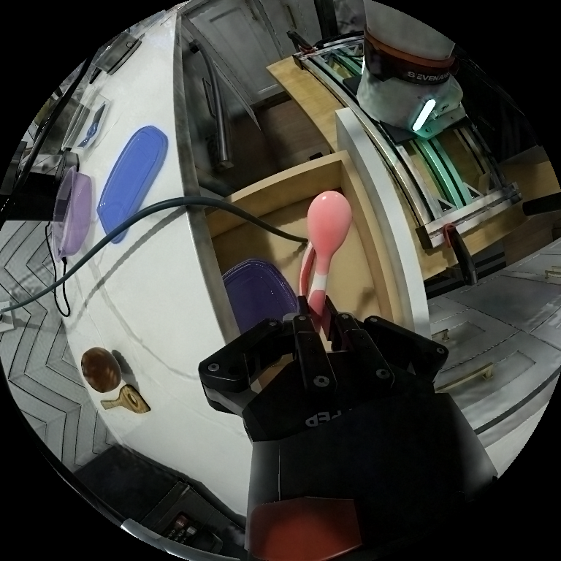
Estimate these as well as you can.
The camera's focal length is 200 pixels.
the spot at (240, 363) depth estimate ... 0.083 m
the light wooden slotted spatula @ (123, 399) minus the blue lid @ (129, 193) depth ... 0.058 m
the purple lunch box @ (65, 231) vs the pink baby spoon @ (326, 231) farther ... the purple lunch box
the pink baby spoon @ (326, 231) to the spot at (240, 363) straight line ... 0.079 m
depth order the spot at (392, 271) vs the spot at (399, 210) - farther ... the spot at (392, 271)
